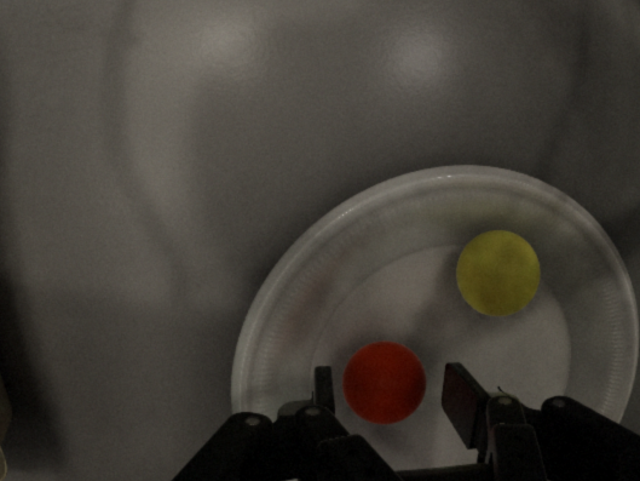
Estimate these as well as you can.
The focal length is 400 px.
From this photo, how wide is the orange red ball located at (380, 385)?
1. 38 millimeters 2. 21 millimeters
1. 38 millimeters

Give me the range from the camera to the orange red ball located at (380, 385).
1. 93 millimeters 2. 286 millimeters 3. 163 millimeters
3. 163 millimeters

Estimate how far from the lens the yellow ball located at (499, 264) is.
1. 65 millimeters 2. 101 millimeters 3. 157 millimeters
3. 157 millimeters

